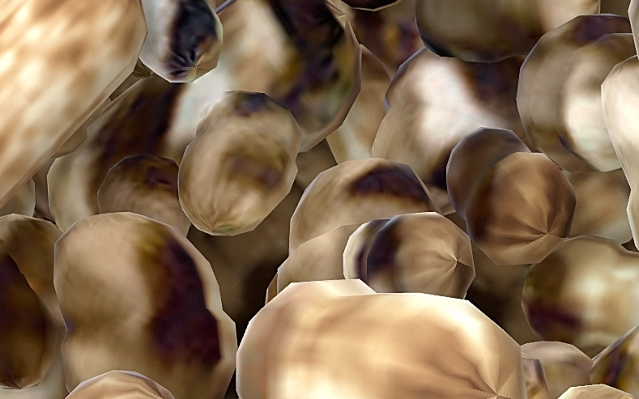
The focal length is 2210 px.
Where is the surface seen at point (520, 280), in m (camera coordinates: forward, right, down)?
(0.419, 0.038, 0.015)

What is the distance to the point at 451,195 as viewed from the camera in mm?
400

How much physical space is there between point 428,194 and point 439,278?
44 millimetres

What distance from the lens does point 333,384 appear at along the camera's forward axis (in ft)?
0.93

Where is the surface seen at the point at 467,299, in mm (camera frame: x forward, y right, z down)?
(418, 28, 19)

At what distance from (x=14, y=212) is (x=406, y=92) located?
0.256 feet

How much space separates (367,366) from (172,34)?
12.9 centimetres

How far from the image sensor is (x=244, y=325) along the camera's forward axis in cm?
42.6

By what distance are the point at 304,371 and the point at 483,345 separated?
0.093ft

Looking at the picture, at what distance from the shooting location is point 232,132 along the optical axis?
0.40 m

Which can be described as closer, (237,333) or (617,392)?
(617,392)

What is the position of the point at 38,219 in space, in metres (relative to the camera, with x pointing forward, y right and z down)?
(0.410, -0.052, 0.004)

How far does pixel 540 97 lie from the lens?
401mm

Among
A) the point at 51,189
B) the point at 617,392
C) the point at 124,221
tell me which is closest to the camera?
the point at 617,392

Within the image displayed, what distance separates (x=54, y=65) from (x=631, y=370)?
0.11m

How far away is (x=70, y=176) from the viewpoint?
423 millimetres

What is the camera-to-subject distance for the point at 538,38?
40.8 centimetres

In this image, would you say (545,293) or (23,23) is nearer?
(23,23)

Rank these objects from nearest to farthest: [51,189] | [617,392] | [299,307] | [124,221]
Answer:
[299,307] → [617,392] → [124,221] → [51,189]

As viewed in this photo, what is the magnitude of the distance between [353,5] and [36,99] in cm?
9.7

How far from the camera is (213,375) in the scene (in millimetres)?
388

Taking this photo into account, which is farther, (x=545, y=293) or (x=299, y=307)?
(x=545, y=293)

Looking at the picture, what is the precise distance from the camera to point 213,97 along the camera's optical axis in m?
0.41
